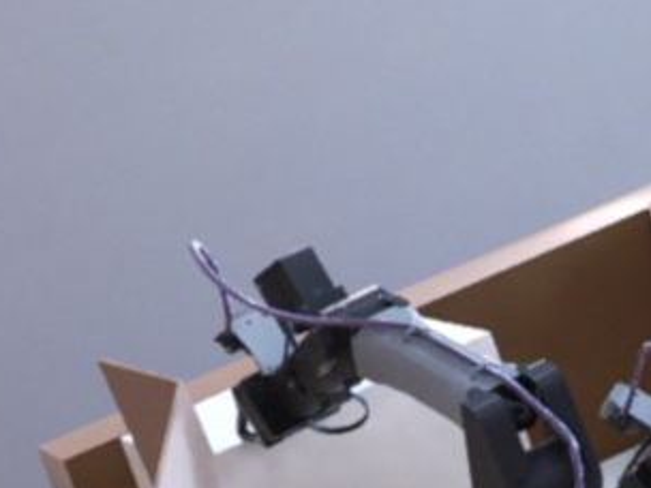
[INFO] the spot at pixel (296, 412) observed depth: 8.1 feet
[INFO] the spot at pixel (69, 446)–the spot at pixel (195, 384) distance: 0.6 feet
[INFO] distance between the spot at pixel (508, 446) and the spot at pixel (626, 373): 2.9 feet
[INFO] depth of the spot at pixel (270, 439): 8.1 feet
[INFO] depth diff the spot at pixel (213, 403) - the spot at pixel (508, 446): 2.0 feet
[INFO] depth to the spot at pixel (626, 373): 9.9 feet
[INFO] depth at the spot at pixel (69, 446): 9.3 feet
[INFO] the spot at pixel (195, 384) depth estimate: 9.6 feet
